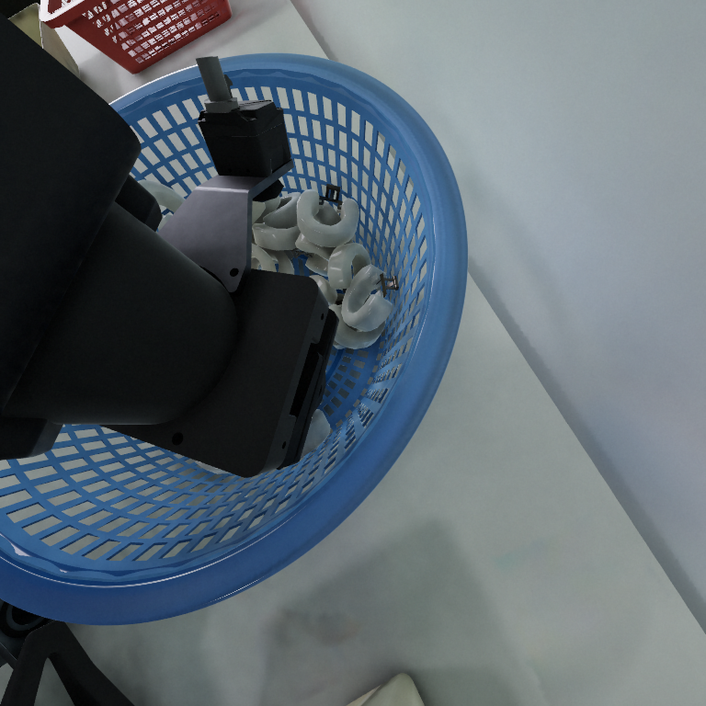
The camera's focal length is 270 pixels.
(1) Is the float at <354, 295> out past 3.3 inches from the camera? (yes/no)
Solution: yes
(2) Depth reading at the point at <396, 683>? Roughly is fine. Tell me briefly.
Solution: I'd estimate 5 inches.
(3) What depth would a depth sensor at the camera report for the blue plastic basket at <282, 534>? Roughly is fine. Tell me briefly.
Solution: Maybe 3 inches.
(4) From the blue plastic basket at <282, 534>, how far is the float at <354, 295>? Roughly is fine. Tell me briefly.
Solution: Around 5 inches, point to point.
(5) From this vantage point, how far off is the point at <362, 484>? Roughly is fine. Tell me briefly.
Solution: Roughly 3 inches.
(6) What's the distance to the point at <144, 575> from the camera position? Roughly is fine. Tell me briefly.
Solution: I'd say 3 inches.
